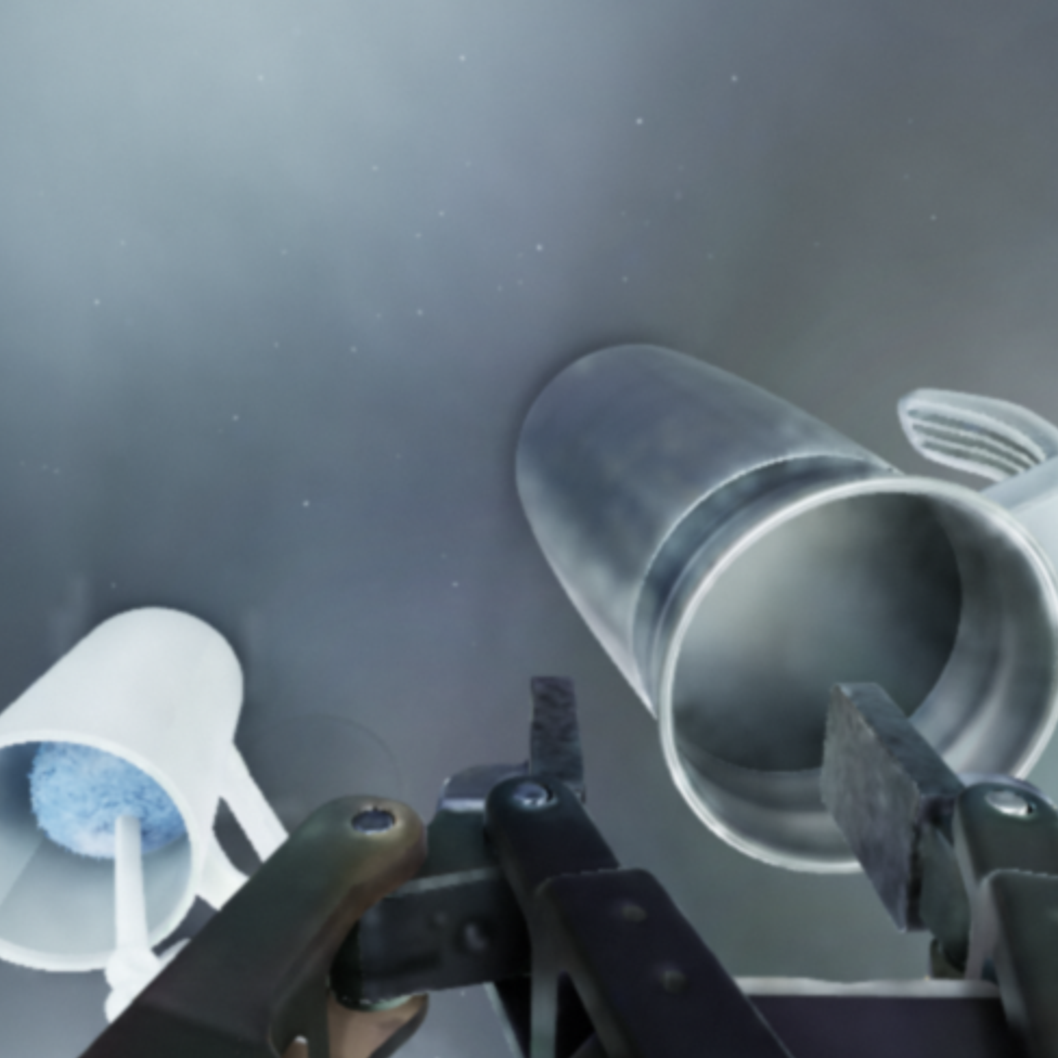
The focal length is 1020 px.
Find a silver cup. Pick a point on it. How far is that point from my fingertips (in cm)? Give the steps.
Where the fingertips would meet: at (697, 727), depth ~ 17.0 cm
Silver cup: at (749, 551), depth ~ 37.8 cm
Forward = object depth - fingertip depth = 37.8 - 17.0 = 20.8 cm
Right of the fingertips ~ 5.7 cm
Down from the fingertips ~ -3.3 cm
Total distance = sqrt(forward**2 + right**2 + down**2) = sqrt(20.8**2 + 5.7**2 + (-3.3)**2) = 21.8 cm
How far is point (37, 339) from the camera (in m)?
0.383
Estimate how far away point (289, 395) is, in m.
0.398
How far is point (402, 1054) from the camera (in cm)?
49.6
